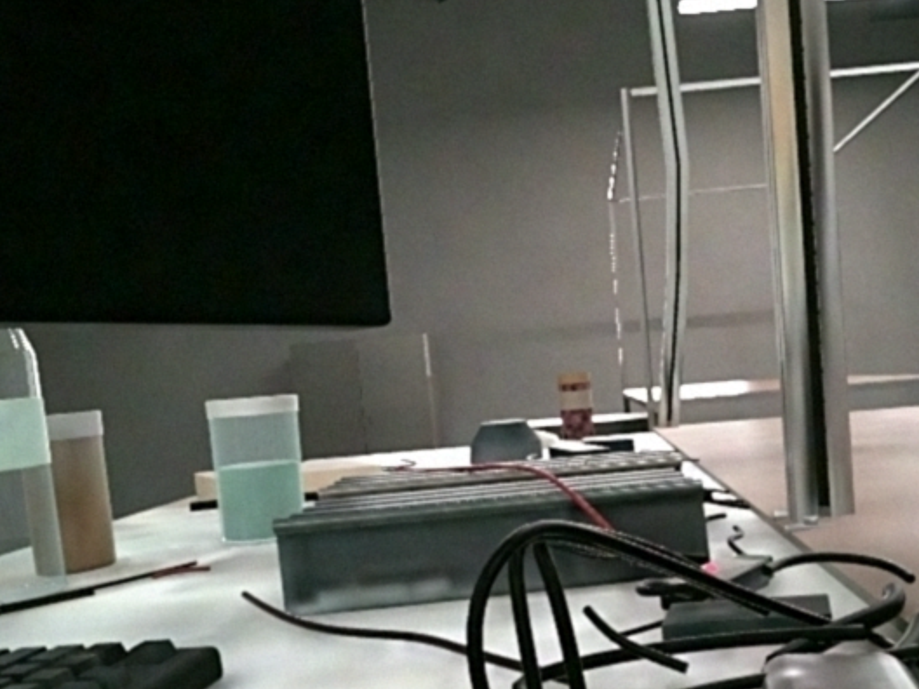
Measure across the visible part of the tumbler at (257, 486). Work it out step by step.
Actual size ≈ 12.5 cm
Edges: (251, 398), (262, 540)
Apparent size = √((262 - 251)² + (540 - 398)²) = 142 px
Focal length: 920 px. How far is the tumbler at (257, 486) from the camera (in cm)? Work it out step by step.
Distance = focal length × actual size / apparent size = 920 × 12.5 / 142 = 81.0 cm
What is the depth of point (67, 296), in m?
0.120
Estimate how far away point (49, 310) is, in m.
0.118
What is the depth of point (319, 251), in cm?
16.2
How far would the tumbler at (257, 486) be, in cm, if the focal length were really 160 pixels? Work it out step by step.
Distance = focal length × actual size / apparent size = 160 × 12.5 / 142 = 14.1 cm
